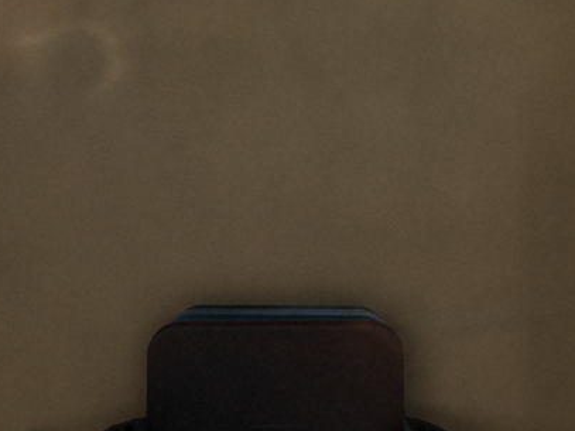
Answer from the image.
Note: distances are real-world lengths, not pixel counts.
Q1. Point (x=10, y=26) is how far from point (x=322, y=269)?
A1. roughly 14.6 cm

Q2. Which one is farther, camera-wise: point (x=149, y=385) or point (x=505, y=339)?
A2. point (x=505, y=339)

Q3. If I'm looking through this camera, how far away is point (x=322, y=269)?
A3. roughly 12.8 cm

